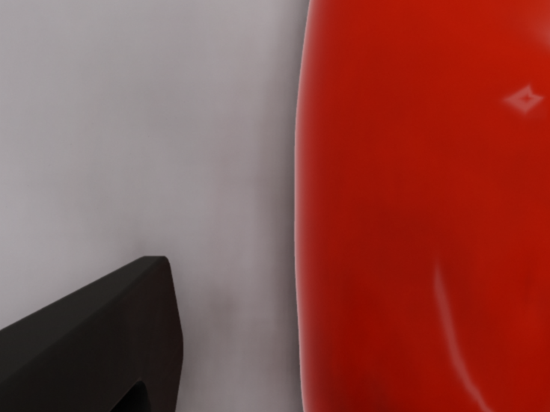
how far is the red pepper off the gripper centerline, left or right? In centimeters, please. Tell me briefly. About 0.9 centimetres left, I think.
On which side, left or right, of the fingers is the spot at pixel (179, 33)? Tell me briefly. Left, as far as I can tell.
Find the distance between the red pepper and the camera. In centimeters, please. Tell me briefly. 9.7 centimetres.
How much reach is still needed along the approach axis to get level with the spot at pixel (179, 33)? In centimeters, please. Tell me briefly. Something like 6.9 centimetres.
